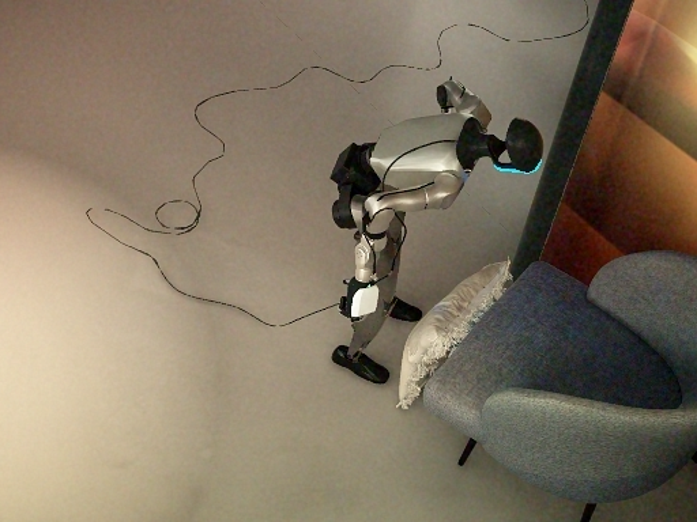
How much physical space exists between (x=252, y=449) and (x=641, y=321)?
1229 mm

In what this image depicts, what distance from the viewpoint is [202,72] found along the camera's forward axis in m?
4.141

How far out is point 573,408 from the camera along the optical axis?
2.218 m

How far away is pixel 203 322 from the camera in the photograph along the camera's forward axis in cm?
319.5

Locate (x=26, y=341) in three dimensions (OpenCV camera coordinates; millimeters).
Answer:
(-1056, 266, 3071)

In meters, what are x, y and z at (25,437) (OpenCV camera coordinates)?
(-0.978, 0.533, 2.834)

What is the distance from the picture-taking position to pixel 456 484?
9.399 feet

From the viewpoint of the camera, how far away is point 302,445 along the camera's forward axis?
2907 millimetres

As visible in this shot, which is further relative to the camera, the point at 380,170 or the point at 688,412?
the point at 380,170

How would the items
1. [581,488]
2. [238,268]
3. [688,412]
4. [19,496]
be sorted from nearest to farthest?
[688,412] < [581,488] < [19,496] < [238,268]

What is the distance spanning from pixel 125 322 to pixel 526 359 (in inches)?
53.34

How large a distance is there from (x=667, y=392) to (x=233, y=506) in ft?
4.235

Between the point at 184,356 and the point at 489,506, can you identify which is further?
the point at 184,356

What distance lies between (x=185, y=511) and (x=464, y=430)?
84.5cm

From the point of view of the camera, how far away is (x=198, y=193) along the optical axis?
3620mm

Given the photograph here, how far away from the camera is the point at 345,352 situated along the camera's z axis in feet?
10.171

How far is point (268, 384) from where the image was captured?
120.09 inches
